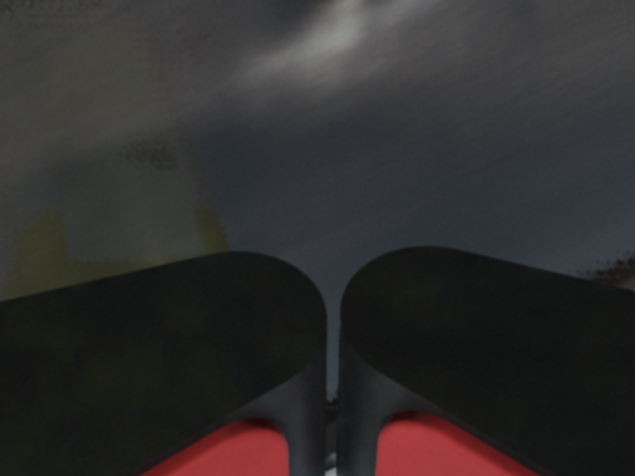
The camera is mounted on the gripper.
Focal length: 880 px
The camera sees the surface at (315, 269) at a depth of 26 centimetres.
The camera sees the surface at (126, 467) at a depth of 10 centimetres.
Seen from the camera, of the surface at (74, 246) and the surface at (441, 374) the further one is the surface at (74, 246).
Between the surface at (143, 383) and the surface at (50, 165), the one that comes first in depth is the surface at (143, 383).
From the viewpoint of this photo, the surface at (428, 93) is 22 centimetres away.
The straight-line distance between the surface at (143, 383) and the surface at (74, 246) is 12 centimetres.
